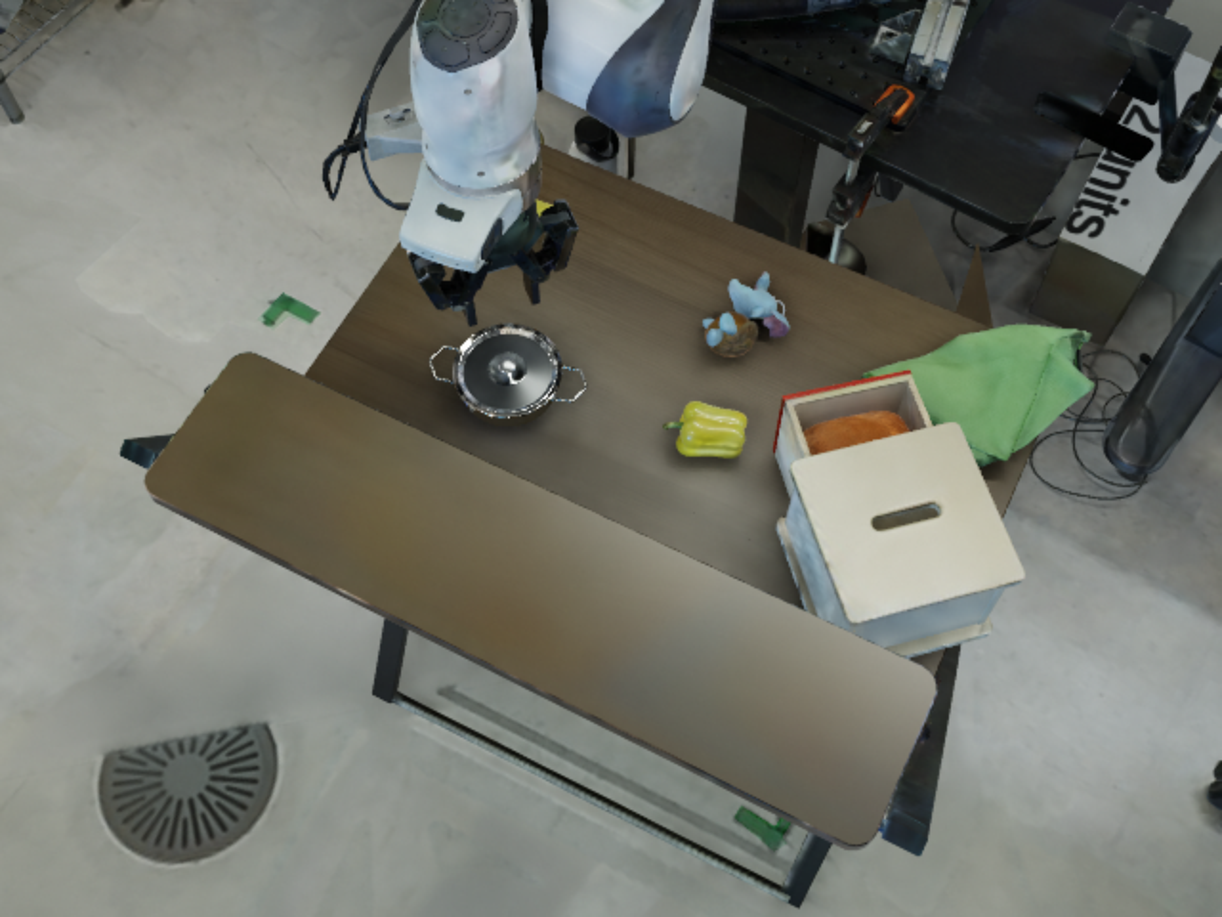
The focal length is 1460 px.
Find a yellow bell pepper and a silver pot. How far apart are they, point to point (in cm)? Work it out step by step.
Yellow bell pepper: pixel (694, 425), depth ≈ 128.6 cm
Silver pot: pixel (501, 421), depth ≈ 132.4 cm
Gap across the image ≈ 17.2 cm
Depth gap = 132.4 − 128.6 = 3.8 cm
Straight-line distance = √(gap across the image² + depth gap²) = √(17.2² + 3.8²) = 17.6 cm
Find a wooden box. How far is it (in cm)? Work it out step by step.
Position in the image: (932, 535)
Edge pixels: (840, 384), (936, 651)
Apparent size = √((936 − 840)² + (651 − 384)²) = 284 px
Actual size ≈ 23.9 cm
Distance = focal length × actual size ÷ apparent size = 1460 × 23.9 ÷ 284 = 122.9 cm
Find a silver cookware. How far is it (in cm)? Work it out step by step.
Position in the image: (493, 377)
Edge pixels: (458, 370), (557, 370)
Apparent size = 557 − 458 = 99 px
Actual size ≈ 9.0 cm
Distance = focal length × actual size ÷ apparent size = 1460 × 9.0 ÷ 99 = 132.7 cm
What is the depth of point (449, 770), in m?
1.901
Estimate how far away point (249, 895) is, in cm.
182.9
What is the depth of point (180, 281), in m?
2.264
